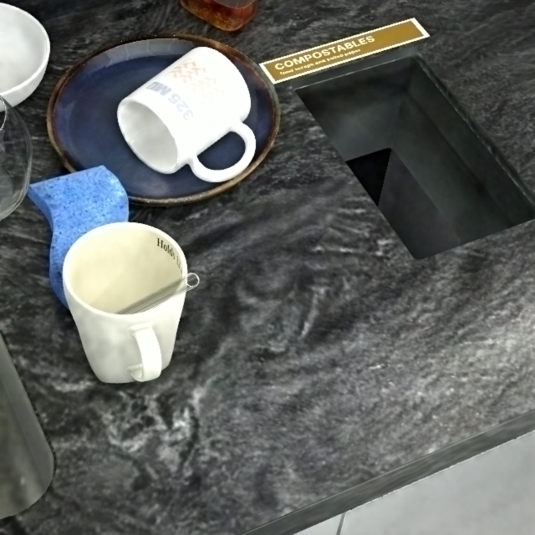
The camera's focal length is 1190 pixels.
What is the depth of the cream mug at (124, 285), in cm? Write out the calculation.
Actual size ≈ 13.0 cm
Endpoints: (124, 222), (124, 382)
Size in the image = 382 − 222 = 160 px
Depth = focal length × actual size / size in the image = 1190 × 13.0 / 160 = 96.7 cm
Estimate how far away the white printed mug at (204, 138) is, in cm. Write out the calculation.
Actual size ≈ 11.5 cm
Endpoints: (158, 73), (233, 177)
Size in the image = √((233 − 158)² + (177 − 73)²) = 128 px
Depth = focal length × actual size / size in the image = 1190 × 11.5 / 128 = 106.9 cm
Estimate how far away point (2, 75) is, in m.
1.16
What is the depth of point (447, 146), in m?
1.25
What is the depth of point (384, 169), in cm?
158.1
